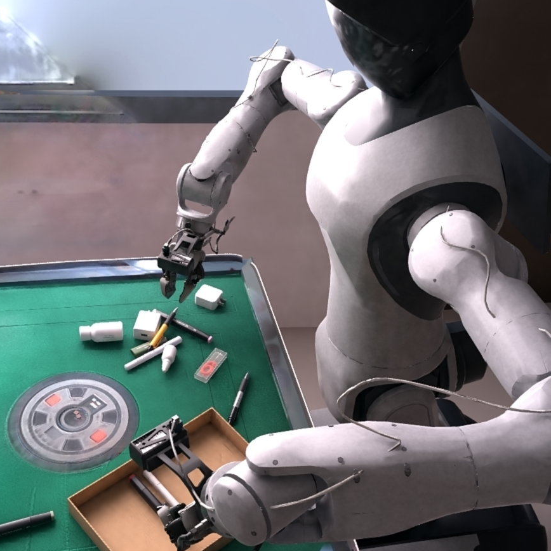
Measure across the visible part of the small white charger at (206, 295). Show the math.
Real size: about 5.8 cm
Opposite edges: (196, 292), (220, 301)
Size in pixels = sqrt((220 - 196)^2 + (301 - 292)^2) = 26 px
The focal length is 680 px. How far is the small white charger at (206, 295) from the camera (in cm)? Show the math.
Depth = focal length * real size / size in pixels = 680 * 5.8 / 26 = 151.7 cm
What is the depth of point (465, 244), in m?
0.842
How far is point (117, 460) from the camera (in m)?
1.227
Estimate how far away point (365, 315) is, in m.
1.154
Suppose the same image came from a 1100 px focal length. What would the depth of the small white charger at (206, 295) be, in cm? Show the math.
Depth = focal length * real size / size in pixels = 1100 * 5.8 / 26 = 245.4 cm
